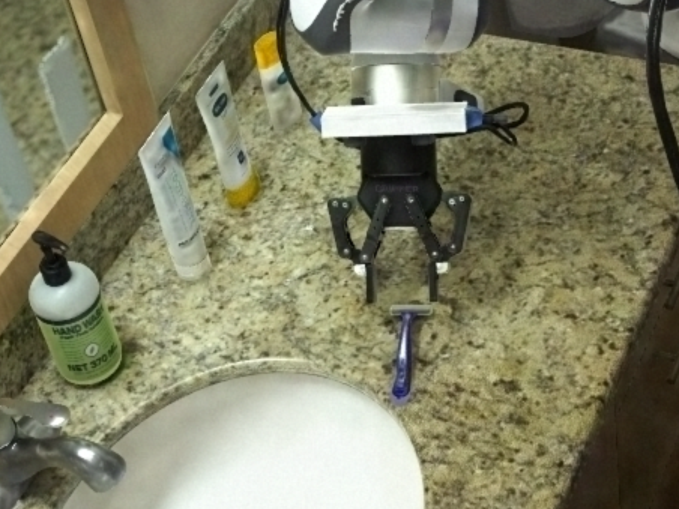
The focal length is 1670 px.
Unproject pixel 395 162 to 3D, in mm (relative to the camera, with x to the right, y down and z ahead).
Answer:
(53, -87, 1583)

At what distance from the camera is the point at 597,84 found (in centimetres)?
185.9

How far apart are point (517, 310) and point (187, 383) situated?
33.4 centimetres

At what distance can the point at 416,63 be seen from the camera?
158.4 cm

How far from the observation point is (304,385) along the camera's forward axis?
1670 millimetres

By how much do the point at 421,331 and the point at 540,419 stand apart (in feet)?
0.538

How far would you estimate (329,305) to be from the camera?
1685 millimetres

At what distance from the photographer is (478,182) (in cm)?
177.8

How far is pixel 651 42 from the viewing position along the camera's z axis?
1092 millimetres

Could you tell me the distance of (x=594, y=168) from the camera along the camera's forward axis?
1.766 metres

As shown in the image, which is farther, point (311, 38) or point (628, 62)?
point (628, 62)

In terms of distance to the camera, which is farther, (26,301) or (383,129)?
(26,301)

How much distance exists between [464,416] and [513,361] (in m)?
0.080

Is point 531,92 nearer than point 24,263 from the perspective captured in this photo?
No

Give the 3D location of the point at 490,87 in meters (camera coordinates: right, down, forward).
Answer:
(0.170, -0.188, 1.884)

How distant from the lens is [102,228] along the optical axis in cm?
174.3

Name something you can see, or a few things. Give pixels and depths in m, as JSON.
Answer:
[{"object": "white tube", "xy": [226, 123], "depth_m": 1.745}, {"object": "pump bottle", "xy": [72, 343], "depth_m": 1.604}]
